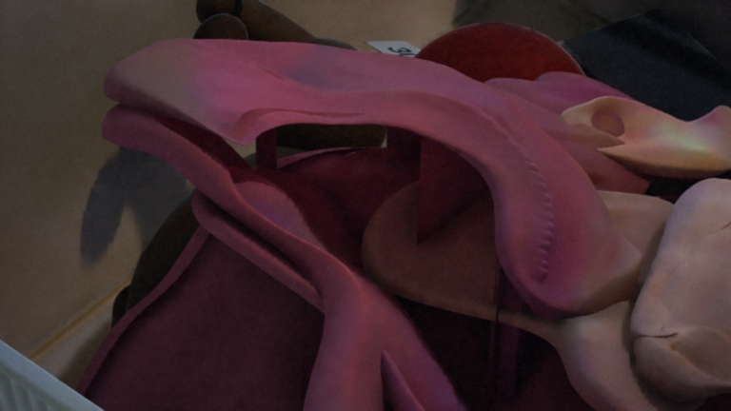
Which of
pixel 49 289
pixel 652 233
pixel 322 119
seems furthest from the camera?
pixel 49 289

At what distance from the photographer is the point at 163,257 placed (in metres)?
0.634

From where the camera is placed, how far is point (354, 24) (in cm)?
76.3

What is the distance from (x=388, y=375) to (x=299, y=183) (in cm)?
9.3

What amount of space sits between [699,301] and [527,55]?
178 mm

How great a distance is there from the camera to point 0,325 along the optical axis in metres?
0.667

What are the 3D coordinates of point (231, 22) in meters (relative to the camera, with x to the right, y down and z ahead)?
(-0.042, -0.058, 0.642)

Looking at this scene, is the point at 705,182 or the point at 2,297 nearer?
the point at 705,182

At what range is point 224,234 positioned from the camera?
0.534 meters

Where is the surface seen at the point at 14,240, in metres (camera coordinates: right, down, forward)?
(-0.113, 0.011, 0.655)

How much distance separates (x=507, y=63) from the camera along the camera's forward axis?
0.691 m

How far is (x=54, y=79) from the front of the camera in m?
0.640

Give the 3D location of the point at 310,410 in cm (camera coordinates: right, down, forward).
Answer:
(-1.4, 5.1, 50.8)

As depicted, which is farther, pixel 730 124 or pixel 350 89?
pixel 730 124

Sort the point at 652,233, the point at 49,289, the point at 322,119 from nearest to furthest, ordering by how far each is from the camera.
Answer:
the point at 322,119, the point at 652,233, the point at 49,289

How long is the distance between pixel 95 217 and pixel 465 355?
161mm

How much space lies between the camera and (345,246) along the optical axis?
578mm

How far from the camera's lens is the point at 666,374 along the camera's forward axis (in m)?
0.520

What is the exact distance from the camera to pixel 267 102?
0.552 m

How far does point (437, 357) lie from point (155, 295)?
8.4 cm

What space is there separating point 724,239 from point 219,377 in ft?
0.481

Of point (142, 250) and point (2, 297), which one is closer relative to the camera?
point (2, 297)

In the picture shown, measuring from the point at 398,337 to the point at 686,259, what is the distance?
0.280 ft
